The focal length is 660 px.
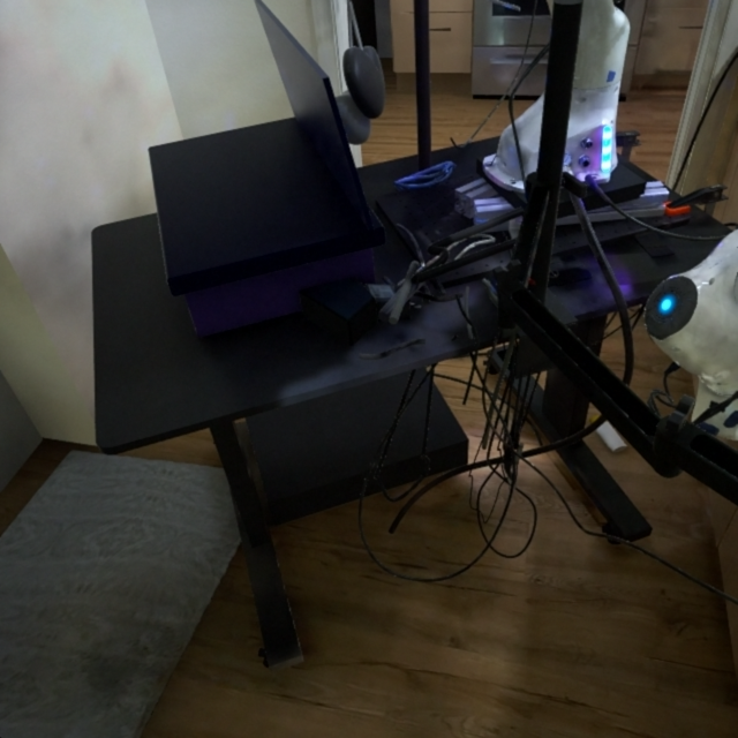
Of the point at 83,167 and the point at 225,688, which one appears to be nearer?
the point at 225,688

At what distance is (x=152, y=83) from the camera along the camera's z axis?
5.998ft

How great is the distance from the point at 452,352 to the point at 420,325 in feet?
0.23

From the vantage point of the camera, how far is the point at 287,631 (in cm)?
131.7

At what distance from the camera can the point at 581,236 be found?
3.516 ft

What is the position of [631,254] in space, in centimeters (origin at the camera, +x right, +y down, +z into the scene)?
(41.6, -18.2, 104.7)

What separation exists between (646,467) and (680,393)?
296 millimetres

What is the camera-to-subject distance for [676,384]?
71.75 inches

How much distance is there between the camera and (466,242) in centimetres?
108.7

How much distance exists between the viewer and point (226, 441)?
1231mm

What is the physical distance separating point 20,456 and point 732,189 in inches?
75.49

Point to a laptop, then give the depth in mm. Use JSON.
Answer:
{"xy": [234, 234], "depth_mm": 893}

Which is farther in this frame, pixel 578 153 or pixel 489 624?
pixel 489 624

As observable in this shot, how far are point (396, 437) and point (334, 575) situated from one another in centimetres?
34.0

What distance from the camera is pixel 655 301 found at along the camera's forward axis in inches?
28.69

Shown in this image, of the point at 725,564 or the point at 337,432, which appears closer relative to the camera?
the point at 725,564

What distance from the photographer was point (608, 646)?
131.2cm

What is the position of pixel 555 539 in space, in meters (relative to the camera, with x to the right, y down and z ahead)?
(0.422, 0.385, 1.498)
